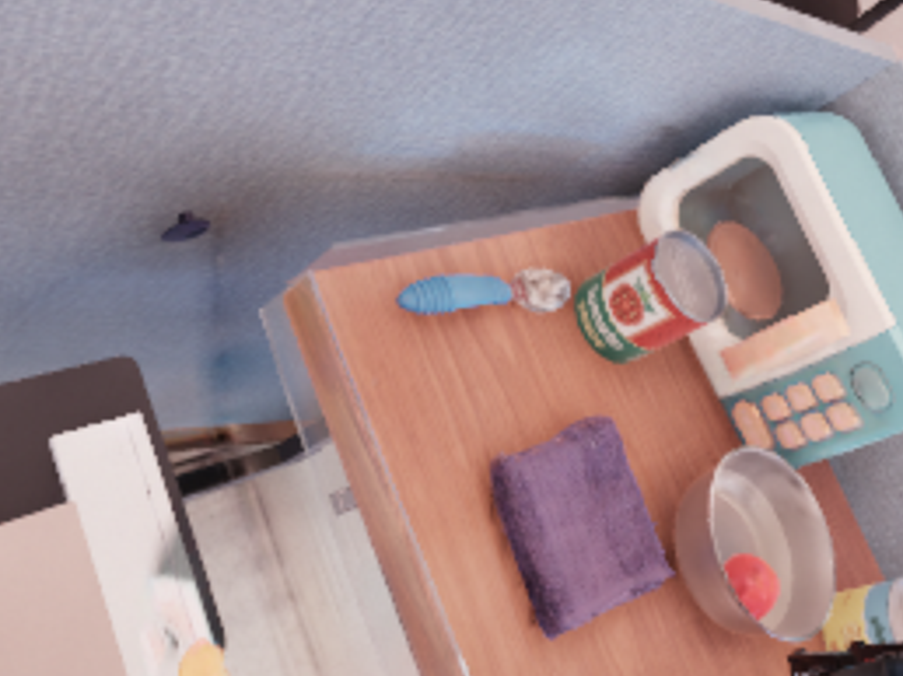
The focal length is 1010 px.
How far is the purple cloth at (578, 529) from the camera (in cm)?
56.1
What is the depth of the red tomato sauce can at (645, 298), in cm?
68.2
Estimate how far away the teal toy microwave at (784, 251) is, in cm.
67.9
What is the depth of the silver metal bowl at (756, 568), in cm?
63.3
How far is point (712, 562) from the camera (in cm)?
61.2
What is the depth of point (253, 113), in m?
0.59
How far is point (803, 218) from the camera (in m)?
0.68
